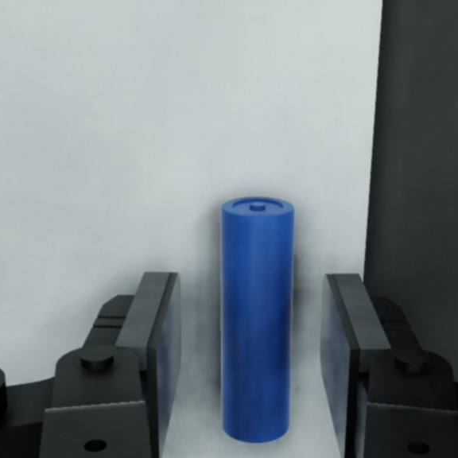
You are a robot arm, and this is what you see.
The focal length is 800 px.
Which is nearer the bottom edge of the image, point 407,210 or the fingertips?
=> the fingertips
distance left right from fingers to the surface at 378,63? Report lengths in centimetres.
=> right 2.5
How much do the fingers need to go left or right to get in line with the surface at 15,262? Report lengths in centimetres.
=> left 5.0
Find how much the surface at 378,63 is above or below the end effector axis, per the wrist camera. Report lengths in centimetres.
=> up 5.0
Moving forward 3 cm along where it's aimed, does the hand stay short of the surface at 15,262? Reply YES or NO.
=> NO
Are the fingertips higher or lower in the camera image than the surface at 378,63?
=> lower
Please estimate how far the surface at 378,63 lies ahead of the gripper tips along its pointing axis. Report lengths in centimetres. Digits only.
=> 1.6
